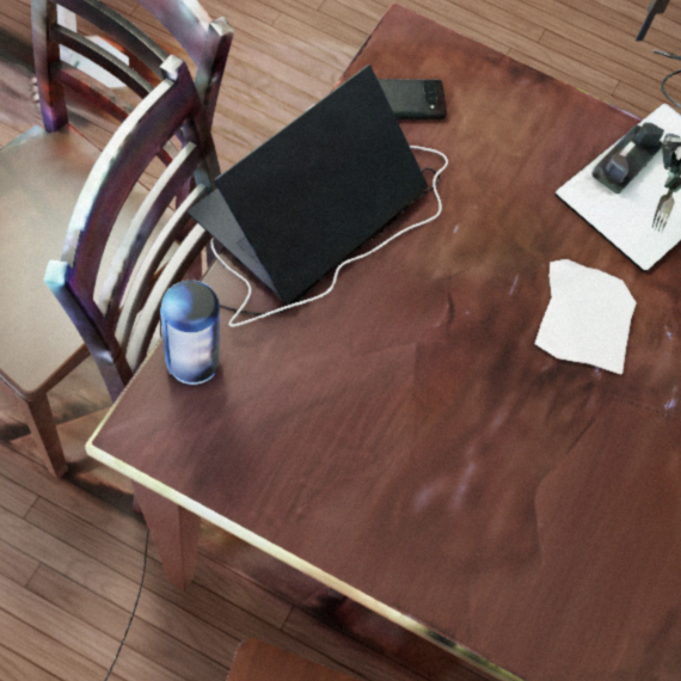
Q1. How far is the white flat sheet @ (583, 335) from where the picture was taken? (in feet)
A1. The white flat sheet @ (583, 335) is at a depth of 5.8ft.

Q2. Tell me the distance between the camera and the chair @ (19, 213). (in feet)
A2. Relative to the camera, the chair @ (19, 213) sits at a depth of 7.0ft.

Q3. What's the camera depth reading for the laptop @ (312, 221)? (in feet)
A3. The range from the camera to the laptop @ (312, 221) is 5.6ft.

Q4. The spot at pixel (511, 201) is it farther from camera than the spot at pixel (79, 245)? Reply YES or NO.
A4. YES.

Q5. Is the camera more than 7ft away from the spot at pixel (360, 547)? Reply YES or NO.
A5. NO.

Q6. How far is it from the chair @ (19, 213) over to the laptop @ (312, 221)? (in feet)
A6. Going straight from the chair @ (19, 213) to the laptop @ (312, 221) covers 2.3ft.

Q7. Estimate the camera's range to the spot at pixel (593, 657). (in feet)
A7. From the viewpoint of this photo, the spot at pixel (593, 657) is 5.0ft away.

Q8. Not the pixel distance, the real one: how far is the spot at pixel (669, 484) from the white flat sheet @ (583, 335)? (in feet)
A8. The actual distance between the spot at pixel (669, 484) and the white flat sheet @ (583, 335) is close to 0.9ft.

